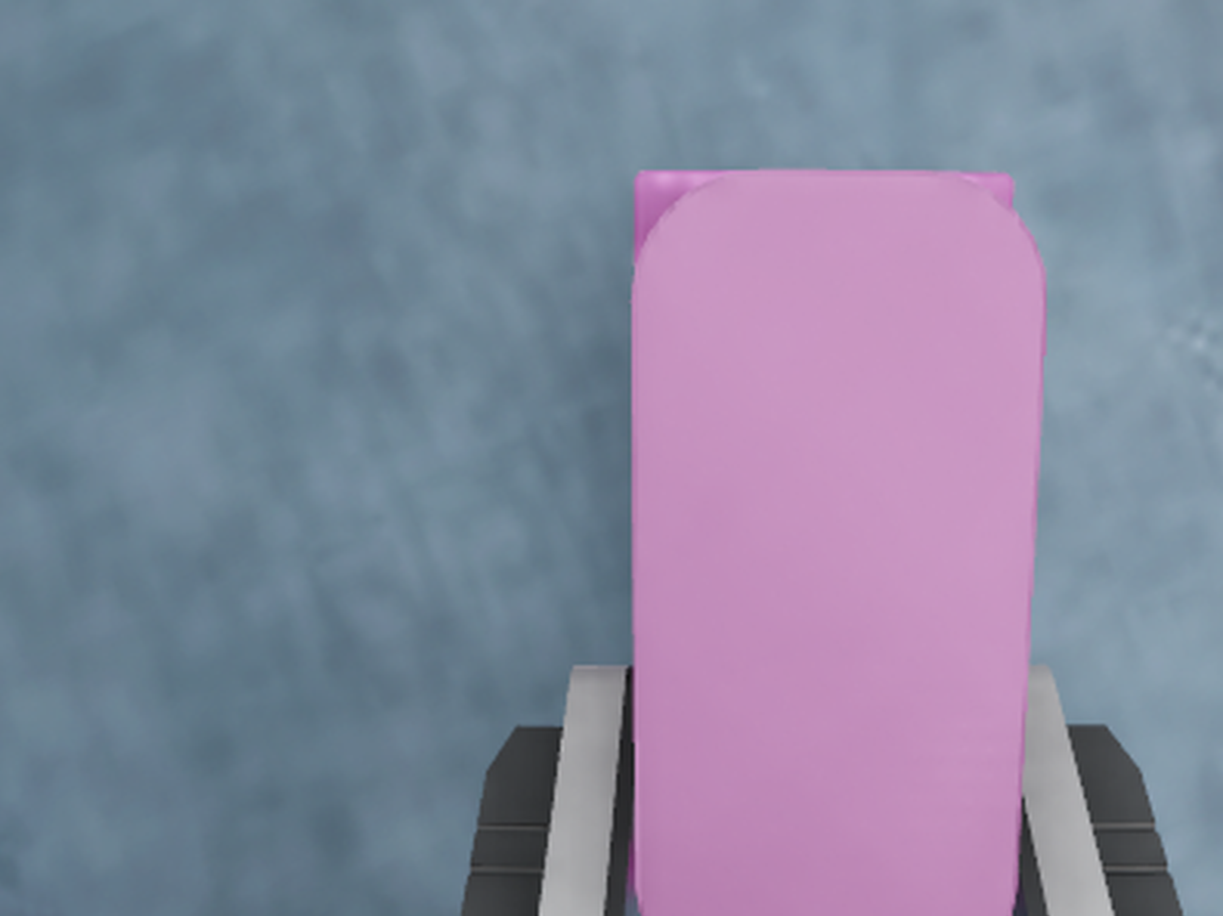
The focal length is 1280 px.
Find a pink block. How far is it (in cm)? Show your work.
Location: (890, 558)
Edges: (635, 581), (1034, 581)
Size in pixels = 1034 - 635 = 399 px
Actual size: about 2.8 cm
Distance from the camera = focal length * actual size / size in pixels = 1280 * 2.8 / 399 = 9.0 cm
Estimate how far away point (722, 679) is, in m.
0.092
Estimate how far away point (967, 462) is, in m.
0.089
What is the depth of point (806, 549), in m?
0.090
